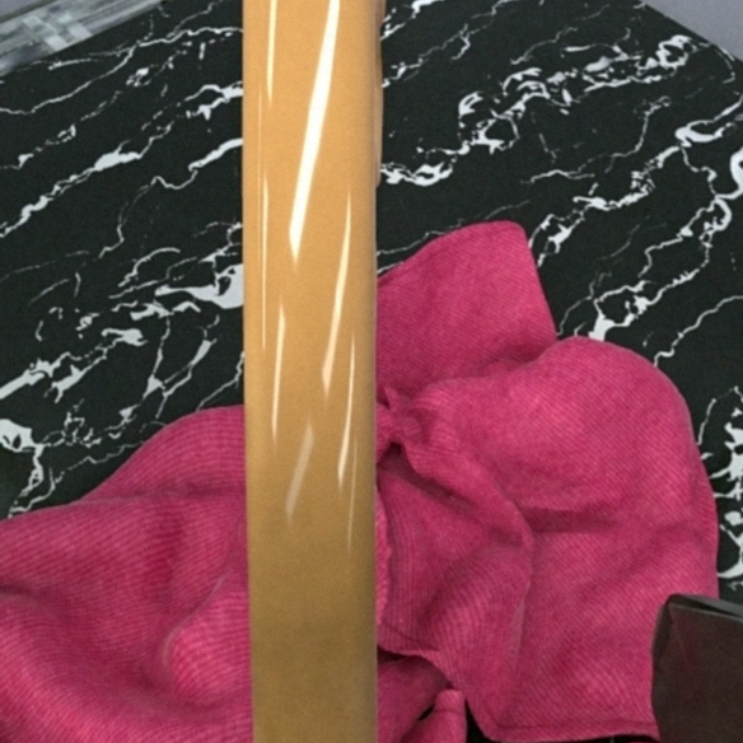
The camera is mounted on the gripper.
Question: how far ahead along the gripper direction is the surface at column 537, row 503
(in cm)
Answer: 24.6

Question: Robot, how far are your fingertips from the surface at column 331, row 167, in cm?
Answer: 4.1

Question: How big is the sideways gap from the hand to the surface at column 318, row 33, and which way, in cm?
Answer: 0.1 to the right

Question: State the lateral offset of the surface at column 537, row 503 with respect to the gripper tips. (in cm)
Answer: 7.0 to the right

Question: Please estimate how far the surface at column 318, row 33 lies ahead of the gripper tips along its pointing axis. (in cm)
Answer: 3.0

